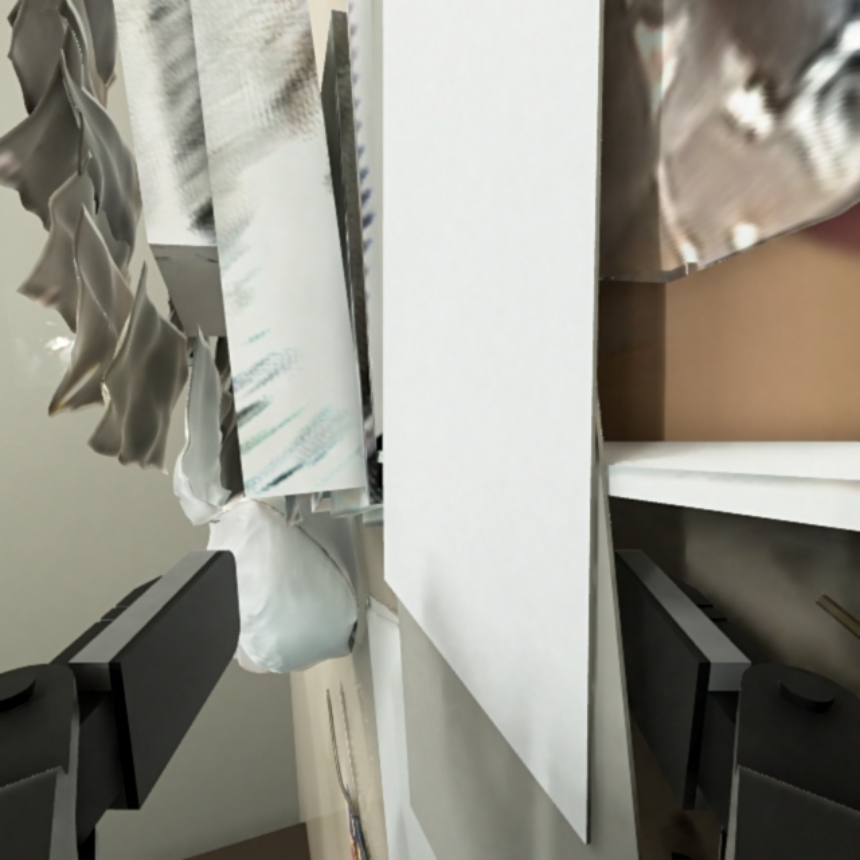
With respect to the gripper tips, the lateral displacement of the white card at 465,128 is 1.1 cm to the right.
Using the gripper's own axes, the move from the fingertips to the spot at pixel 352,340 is 3.4 cm to the left, 4.7 cm up and 14.7 cm forward.
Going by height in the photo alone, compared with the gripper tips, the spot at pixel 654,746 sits lower.
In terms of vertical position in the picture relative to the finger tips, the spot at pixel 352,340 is further up.
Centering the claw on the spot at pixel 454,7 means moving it 0.9 cm to the right and 12.9 cm up.
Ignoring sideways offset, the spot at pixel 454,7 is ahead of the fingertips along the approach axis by 4.6 cm.
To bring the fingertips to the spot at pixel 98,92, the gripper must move 20.2 cm to the left, 19.6 cm up and 25.6 cm forward.
